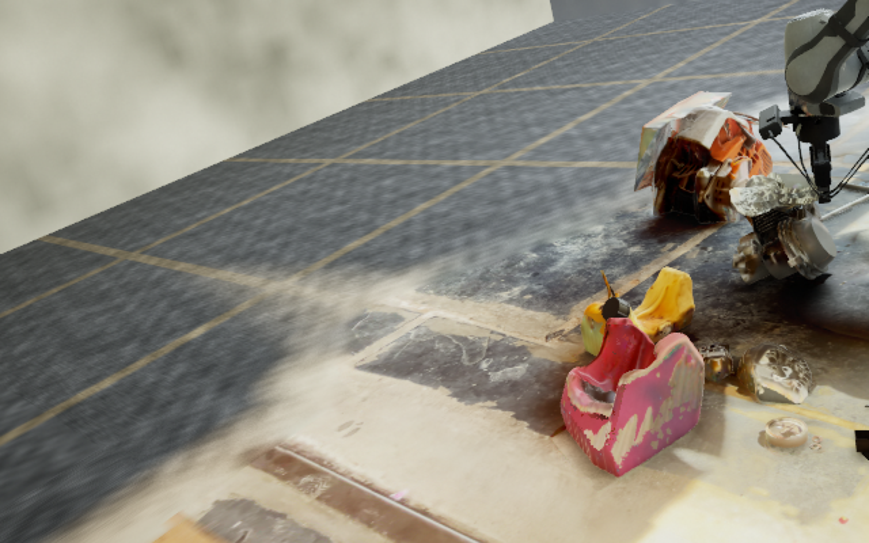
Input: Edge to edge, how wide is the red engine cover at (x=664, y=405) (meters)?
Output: I'd say 0.24 meters.
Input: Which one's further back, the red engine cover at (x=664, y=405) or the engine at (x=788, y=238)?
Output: It's the engine.
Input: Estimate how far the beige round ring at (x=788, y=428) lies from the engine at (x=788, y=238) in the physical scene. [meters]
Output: Close to 0.48 meters.
